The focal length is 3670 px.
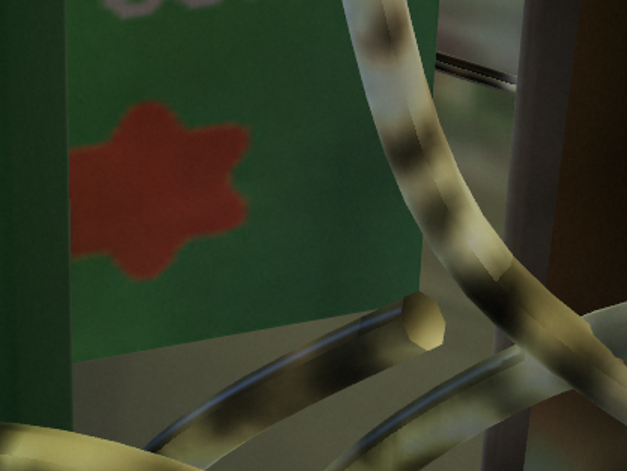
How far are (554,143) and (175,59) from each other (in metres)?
0.126

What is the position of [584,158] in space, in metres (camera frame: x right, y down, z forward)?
(0.039, -0.011, 0.523)

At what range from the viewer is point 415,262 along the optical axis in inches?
27.20

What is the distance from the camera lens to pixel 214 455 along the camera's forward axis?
490mm

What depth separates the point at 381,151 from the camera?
67.0cm

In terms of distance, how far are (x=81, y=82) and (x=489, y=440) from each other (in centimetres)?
10.9

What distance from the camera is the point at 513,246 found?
1.799ft

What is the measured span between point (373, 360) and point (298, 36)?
0.189m

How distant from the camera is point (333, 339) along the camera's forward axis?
1.541 ft

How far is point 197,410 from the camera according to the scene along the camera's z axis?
49.0 cm

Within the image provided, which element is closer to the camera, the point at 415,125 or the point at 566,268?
the point at 415,125

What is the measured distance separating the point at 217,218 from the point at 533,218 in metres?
0.136

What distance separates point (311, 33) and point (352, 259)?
0.056 meters

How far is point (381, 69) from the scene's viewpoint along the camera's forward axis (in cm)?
45.6

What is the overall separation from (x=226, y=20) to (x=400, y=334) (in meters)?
0.188

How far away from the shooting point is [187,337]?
2.253 ft

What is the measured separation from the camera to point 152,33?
0.637 meters

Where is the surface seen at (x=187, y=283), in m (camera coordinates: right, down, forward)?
(-0.023, 0.009, 0.678)

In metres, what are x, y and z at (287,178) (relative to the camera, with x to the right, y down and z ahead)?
(-0.005, -0.010, 0.668)
